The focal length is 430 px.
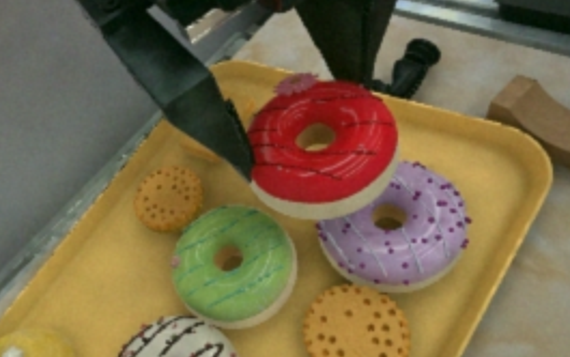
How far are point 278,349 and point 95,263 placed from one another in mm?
134

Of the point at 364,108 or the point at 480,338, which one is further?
the point at 480,338

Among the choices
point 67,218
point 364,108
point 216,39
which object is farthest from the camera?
point 216,39

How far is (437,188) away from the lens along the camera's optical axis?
0.229 meters

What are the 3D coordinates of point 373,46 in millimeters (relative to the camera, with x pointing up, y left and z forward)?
(54, -33, 199)

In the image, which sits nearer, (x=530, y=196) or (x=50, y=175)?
(x=530, y=196)

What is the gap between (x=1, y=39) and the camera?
266 mm

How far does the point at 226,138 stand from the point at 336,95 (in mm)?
59

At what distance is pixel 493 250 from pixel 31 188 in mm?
328

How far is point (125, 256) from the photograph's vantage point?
0.870ft

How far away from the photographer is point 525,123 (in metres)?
0.258

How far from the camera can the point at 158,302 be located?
0.245 metres

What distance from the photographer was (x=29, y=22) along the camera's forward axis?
0.277m

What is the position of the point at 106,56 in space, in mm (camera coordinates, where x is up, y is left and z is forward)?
(101, 149, 341)

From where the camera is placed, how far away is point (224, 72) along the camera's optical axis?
333 mm

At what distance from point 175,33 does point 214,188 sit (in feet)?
0.598

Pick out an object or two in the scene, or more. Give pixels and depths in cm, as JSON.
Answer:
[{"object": "round orange biscuit", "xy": [155, 205], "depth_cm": 27.1}, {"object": "green donut", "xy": [265, 267], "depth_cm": 21.8}, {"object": "purple donut", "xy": [375, 263], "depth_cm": 21.4}, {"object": "red donut", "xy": [312, 102], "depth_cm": 20.5}]

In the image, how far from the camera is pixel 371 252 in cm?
21.5
